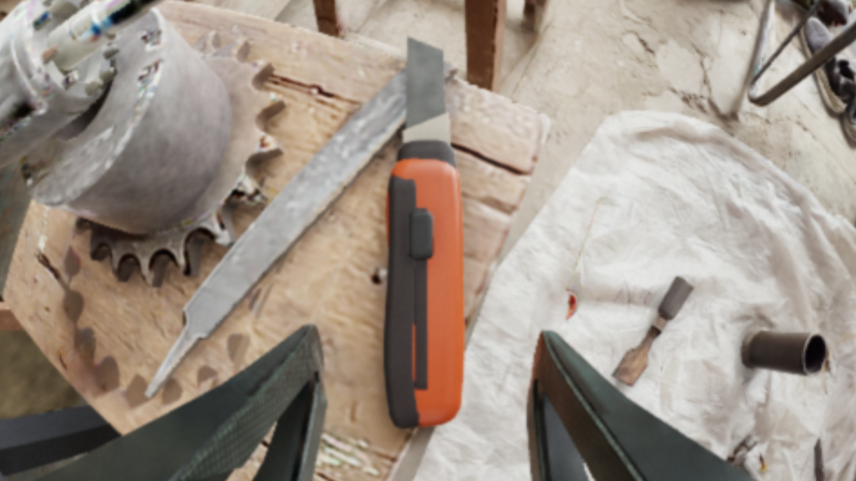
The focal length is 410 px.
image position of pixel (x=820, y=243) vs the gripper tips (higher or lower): higher
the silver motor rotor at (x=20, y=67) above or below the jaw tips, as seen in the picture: above
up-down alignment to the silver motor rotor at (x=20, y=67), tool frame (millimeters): up: 82
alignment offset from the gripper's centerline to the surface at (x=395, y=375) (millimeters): left: 12; down: 49
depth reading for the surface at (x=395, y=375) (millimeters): 151
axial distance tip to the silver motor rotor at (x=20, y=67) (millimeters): 18
